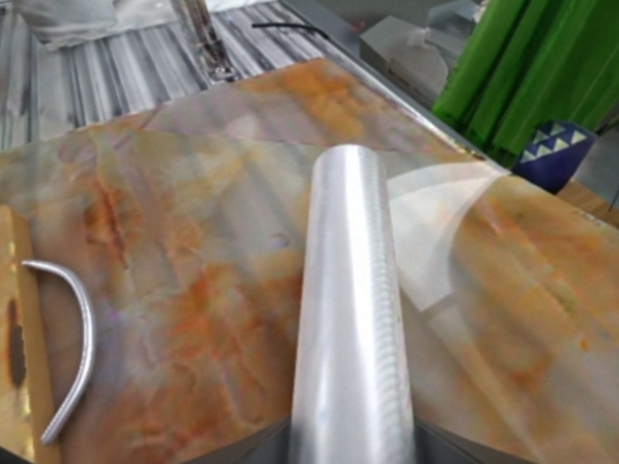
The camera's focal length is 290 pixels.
So how far away from us is the shiny silver roll near column 367, row 371 in this picture? Answer in a sentence.

It's about 3.3 inches away.

Depth of pixel column 425, row 62 from the viewer? Answer in a sentence.

That's 59.8 inches.

The shiny silver roll near column 367, row 371 to pixel column 535, row 144, how far? Tell me briefly.

Best guess: 49.2 inches.

Measure pixel column 569, row 188 to pixel column 479, row 122, straight line. Tell me briefly.

Around 20.6 inches, point to point.

i need the depth for pixel column 479, row 122
Answer in a sentence.

The camera is 42.9 inches from pixel column 479, row 122.

Going by depth from the camera, is pixel column 569, row 188 the nearer one relative to pixel column 182, row 262?

No.

Pixel column 156, row 331 and pixel column 535, row 144: how much farther off is the second one? Answer in a sentence.

Pixel column 535, row 144 is farther by 31.1 inches.

